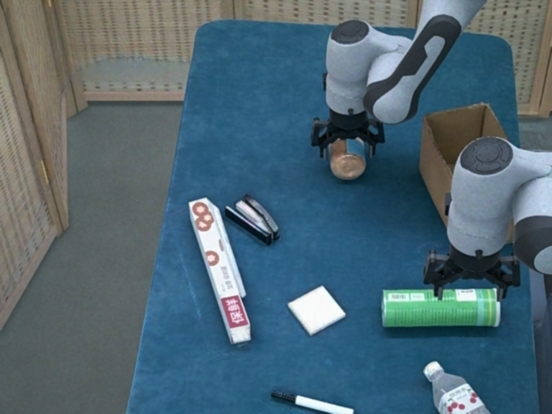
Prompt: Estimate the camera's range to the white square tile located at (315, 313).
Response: 2.23 meters

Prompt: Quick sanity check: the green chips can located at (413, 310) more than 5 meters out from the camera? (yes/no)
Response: no

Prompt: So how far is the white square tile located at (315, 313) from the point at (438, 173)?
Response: 0.37 meters

